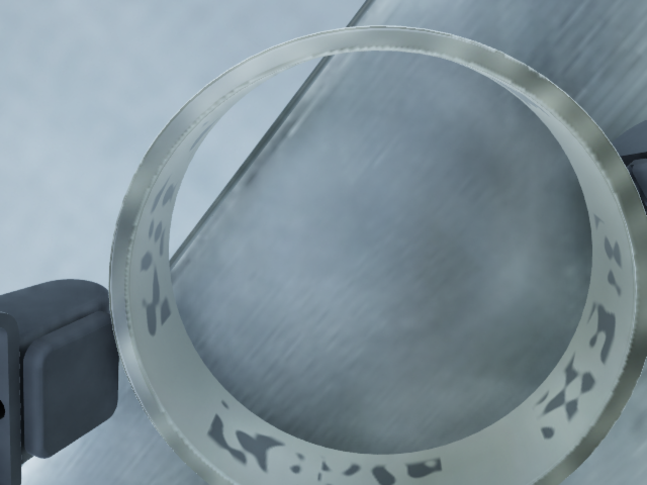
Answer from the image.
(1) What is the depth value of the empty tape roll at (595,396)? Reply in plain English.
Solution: The empty tape roll at (595,396) sits 4.7 inches from the camera.
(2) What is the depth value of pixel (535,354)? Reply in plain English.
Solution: Pixel (535,354) sits 6.9 inches from the camera.
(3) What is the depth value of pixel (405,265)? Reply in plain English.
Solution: Pixel (405,265) sits 6.7 inches from the camera.
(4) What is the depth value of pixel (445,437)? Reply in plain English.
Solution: Pixel (445,437) sits 7.1 inches from the camera.
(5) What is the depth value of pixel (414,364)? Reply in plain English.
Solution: Pixel (414,364) sits 7.0 inches from the camera.
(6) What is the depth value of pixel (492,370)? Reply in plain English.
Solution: Pixel (492,370) sits 7.0 inches from the camera.
